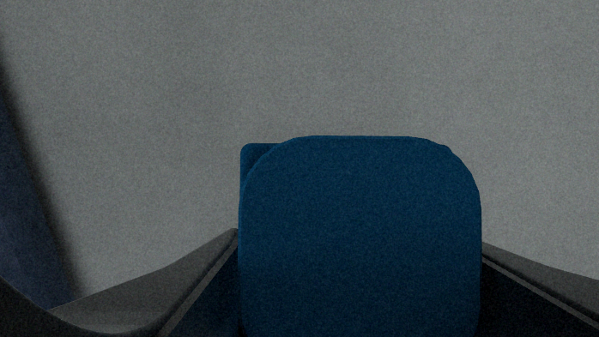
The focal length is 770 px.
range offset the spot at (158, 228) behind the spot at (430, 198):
94 millimeters
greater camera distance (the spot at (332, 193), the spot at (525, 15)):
the spot at (525, 15)
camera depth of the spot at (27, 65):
187 millimeters
